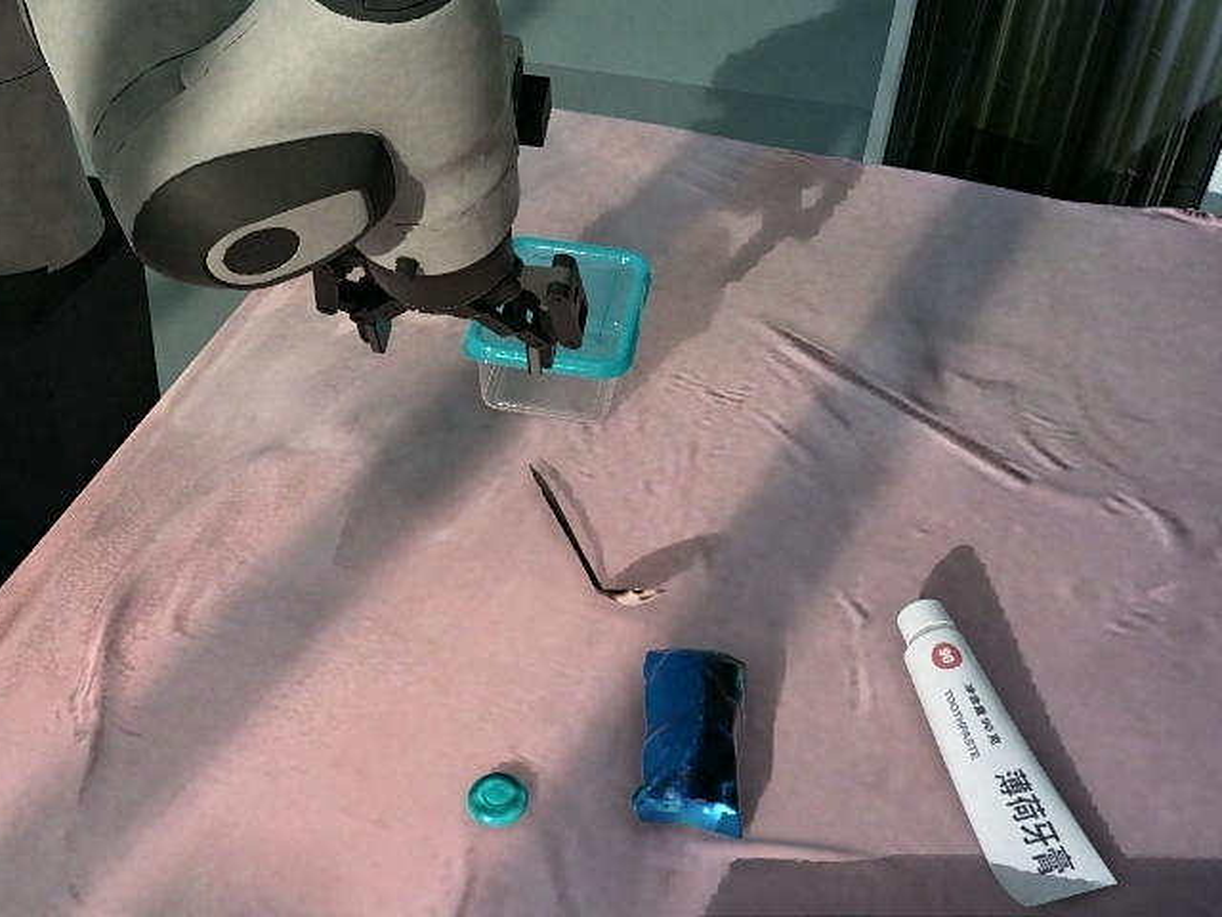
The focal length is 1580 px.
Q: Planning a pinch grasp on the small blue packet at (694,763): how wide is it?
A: Approx. 2.0 in
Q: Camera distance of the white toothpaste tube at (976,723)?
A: Approx. 32.1 in
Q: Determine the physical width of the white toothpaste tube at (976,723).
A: Approx. 1.7 in
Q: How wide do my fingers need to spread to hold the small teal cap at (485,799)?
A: Approx. 1.2 in
